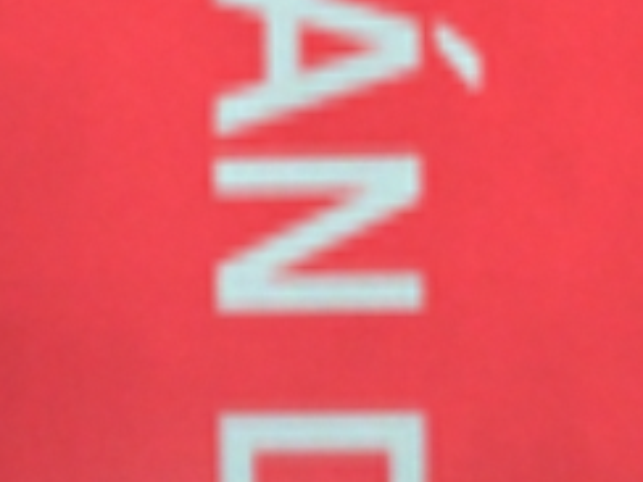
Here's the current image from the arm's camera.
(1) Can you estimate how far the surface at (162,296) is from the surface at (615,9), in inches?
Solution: approx. 1.1 inches
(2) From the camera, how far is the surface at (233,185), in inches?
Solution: approx. 5.0 inches
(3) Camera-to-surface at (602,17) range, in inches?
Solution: approx. 4.9 inches
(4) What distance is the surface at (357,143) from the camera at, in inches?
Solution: approx. 5.0 inches
